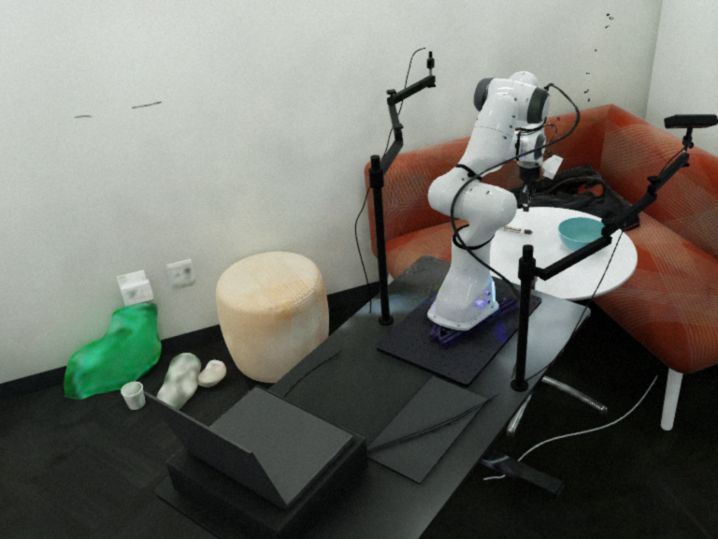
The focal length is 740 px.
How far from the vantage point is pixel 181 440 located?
1669 millimetres

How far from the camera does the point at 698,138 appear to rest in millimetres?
3363

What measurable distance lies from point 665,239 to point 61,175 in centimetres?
245.0

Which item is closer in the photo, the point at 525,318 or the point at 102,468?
the point at 525,318

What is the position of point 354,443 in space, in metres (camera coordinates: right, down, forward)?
(-0.010, 0.399, 1.702)

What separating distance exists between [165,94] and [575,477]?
2076 mm

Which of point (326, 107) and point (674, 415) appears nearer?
point (674, 415)

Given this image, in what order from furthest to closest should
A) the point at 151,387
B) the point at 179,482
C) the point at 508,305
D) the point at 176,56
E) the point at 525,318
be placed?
the point at 151,387
the point at 176,56
the point at 508,305
the point at 525,318
the point at 179,482

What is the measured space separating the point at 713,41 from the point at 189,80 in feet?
7.188

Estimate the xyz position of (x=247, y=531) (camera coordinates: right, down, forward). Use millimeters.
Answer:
(-242, 566, 1601)

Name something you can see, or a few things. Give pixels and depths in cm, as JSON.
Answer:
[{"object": "beige pouf", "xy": [272, 299], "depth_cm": 297.7}, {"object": "laptop", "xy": [290, 443], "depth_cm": 169.4}, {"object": "white cup", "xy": [131, 397], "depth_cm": 307.2}, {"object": "green bag", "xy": [120, 355], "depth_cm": 318.8}]

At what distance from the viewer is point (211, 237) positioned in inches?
125.55

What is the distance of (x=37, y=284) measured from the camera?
302.6 centimetres

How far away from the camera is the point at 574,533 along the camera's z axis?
2469 millimetres

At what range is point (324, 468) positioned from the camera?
64.30 inches

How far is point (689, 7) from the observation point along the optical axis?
10.572ft

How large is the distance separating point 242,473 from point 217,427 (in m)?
0.234

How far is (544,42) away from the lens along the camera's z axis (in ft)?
10.718
